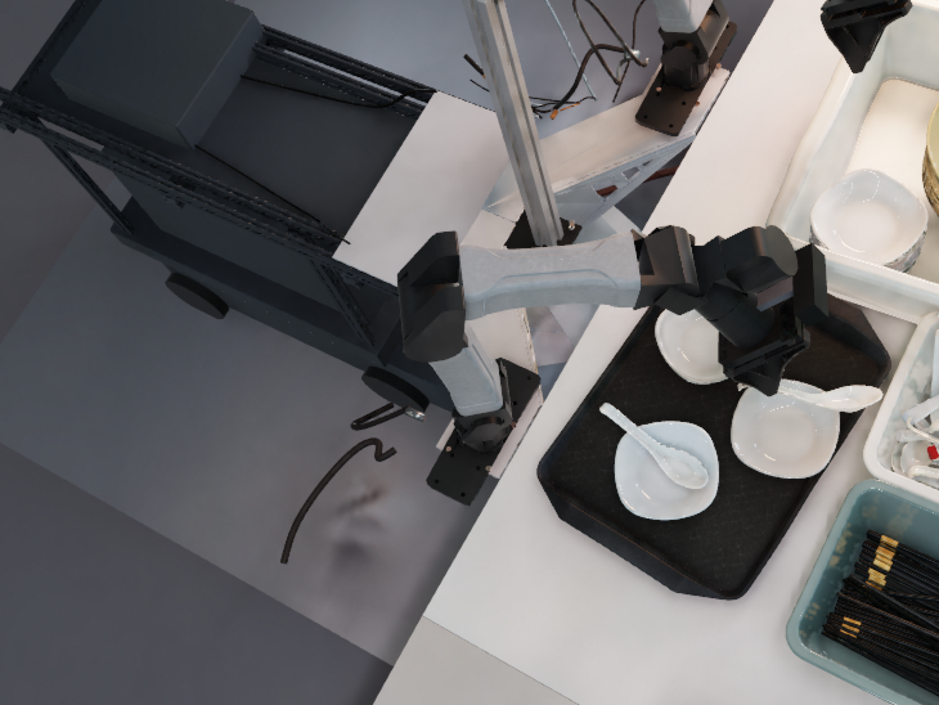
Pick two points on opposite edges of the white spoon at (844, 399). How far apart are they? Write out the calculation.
Actual size ≈ 9.3 cm
Opposite edges: (794, 399), (879, 399)
Size in the image = 879 - 794 = 85 px
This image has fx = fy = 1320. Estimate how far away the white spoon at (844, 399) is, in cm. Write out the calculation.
Distance = focal length · actual size / size in the image = 1320 · 9.3 / 85 = 144.4 cm
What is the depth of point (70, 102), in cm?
215.0
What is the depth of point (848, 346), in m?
1.68
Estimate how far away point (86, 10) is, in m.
2.22
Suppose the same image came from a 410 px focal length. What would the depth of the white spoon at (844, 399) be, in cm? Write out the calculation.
Distance = focal length · actual size / size in the image = 410 · 9.3 / 85 = 44.9 cm
